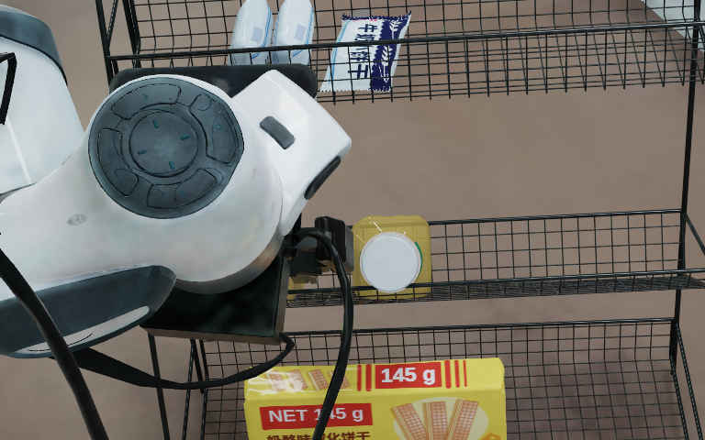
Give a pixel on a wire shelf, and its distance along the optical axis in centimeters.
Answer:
(136, 44), 117.8 centimeters

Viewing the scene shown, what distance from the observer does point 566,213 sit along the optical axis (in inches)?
61.14

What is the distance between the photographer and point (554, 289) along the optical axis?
3.966 feet

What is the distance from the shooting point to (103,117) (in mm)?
780

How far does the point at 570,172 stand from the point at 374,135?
0.657 feet

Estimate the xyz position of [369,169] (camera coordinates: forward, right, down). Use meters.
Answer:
(1.621, 0.016, -0.049)

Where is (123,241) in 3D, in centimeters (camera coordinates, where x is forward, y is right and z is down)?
(78.9, -10.7, 1.0)

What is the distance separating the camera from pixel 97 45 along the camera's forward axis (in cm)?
181.6

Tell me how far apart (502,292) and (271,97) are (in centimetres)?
33.0

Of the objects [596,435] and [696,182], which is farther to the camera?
[696,182]

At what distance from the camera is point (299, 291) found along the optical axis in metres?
1.154

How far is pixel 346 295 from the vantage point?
989mm

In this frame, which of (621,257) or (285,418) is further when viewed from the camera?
(621,257)

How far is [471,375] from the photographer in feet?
4.134

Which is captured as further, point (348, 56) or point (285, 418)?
point (285, 418)

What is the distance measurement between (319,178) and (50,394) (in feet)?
1.827

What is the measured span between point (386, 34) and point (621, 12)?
0.723m

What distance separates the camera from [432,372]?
126.5cm
